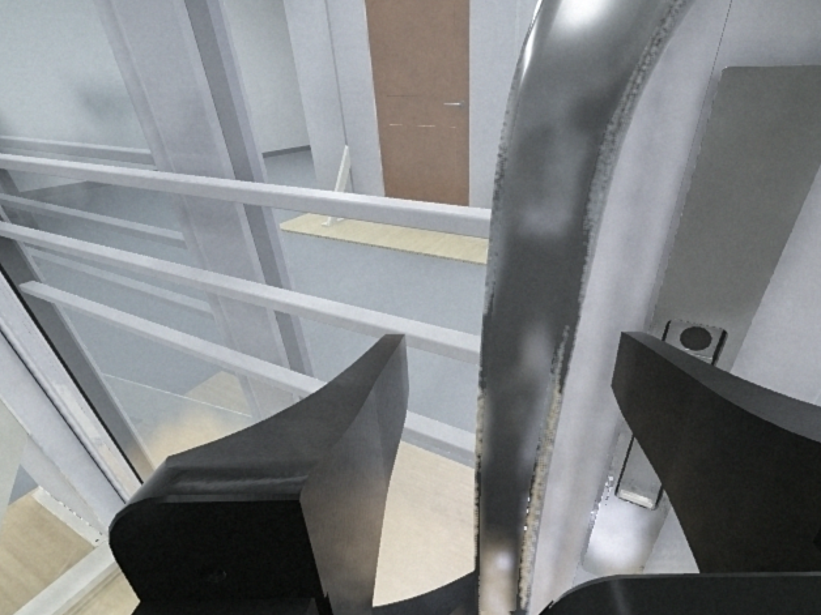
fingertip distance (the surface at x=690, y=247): 2.4 inches
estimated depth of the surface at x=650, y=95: 4.1 inches
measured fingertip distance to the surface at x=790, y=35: 4.1 inches
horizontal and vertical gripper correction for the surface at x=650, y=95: 1.4 inches right, 2.9 inches up
